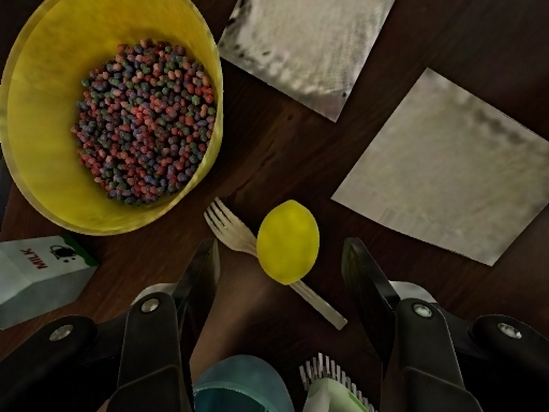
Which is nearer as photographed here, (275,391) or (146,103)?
(275,391)

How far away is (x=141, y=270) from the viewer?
0.704 ft

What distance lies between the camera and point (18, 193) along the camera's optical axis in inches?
9.56

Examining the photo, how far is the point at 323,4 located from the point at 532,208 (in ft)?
0.724

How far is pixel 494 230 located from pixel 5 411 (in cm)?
24.1

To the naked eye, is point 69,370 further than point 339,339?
No

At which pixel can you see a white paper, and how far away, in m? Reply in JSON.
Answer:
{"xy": [489, 185], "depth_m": 0.158}

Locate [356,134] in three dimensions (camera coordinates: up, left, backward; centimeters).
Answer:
(5.8, -6.7, -17.6)

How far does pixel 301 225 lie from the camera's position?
0.145m

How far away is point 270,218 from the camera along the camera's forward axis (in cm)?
15.2

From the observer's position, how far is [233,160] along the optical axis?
0.196 meters

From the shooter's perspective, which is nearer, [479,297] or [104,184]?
[479,297]

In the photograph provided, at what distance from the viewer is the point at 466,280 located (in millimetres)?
163

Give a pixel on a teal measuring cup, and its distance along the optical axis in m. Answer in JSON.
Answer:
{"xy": [230, 371], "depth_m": 0.152}

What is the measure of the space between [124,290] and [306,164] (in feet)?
0.711

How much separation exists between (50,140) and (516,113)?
36.1 centimetres

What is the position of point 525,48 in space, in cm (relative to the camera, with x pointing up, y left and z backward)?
(11.2, -18.0, -15.5)

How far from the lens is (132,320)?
57mm

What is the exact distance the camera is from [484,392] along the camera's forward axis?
5.5 cm

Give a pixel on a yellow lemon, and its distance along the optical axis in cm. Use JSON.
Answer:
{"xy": [286, 243], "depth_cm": 14.1}
